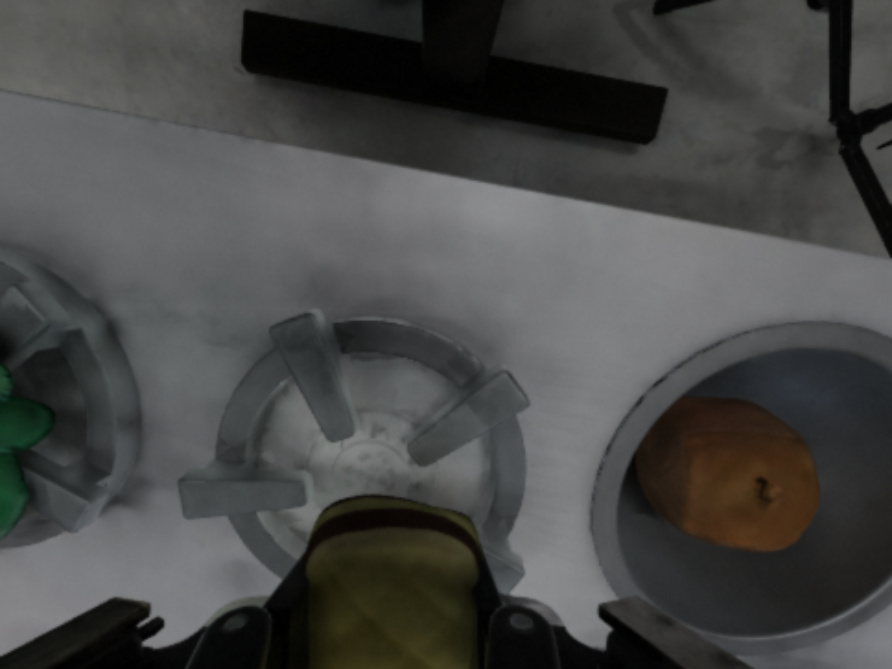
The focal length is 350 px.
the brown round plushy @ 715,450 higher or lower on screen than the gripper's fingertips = higher
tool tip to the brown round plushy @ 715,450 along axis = 2.0 in
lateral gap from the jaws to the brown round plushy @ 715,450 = 5.8 in right
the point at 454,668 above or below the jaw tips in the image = below
